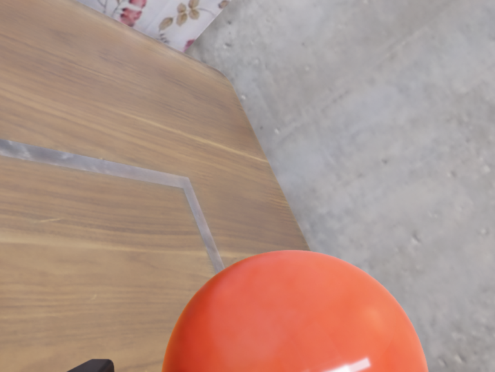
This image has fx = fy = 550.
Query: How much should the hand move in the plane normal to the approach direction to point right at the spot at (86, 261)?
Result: Move the gripper 15.6cm to the left and 8.3cm down.
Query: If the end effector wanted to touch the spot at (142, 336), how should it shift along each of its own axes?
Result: The TCP reaches the spot at (142, 336) after a tool-frame translation of 10.9cm to the left, 14.4cm down and 32.2cm forward.
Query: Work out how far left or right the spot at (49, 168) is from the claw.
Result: Looks like 19.7cm to the left.
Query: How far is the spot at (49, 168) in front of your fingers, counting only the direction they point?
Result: Estimated 37.1cm.
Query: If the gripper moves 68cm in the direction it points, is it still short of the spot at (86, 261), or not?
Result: nope
